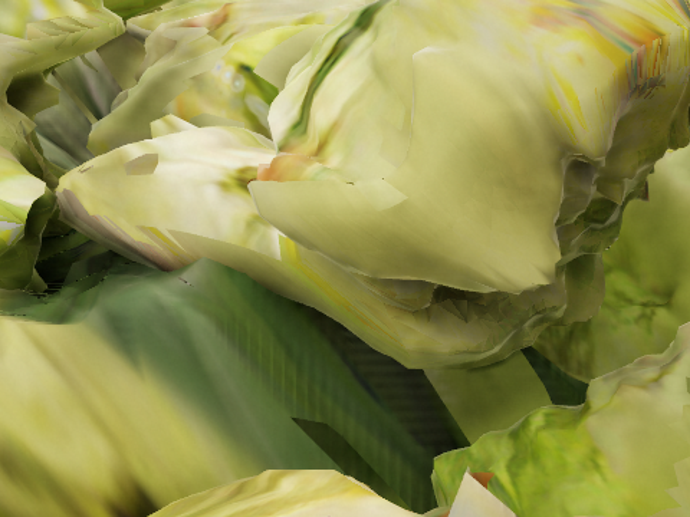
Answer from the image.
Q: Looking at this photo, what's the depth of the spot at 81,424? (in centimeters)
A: About 24.3 cm from the camera.
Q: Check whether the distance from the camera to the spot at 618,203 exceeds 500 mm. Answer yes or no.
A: No.
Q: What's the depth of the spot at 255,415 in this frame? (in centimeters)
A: Roughly 25.9 cm.
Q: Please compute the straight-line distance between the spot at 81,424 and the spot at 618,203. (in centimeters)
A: It comes to 14.4 cm.
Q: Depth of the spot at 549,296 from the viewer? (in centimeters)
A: Approximately 25.0 cm.
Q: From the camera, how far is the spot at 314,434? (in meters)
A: It's roughly 0.267 m from the lens.
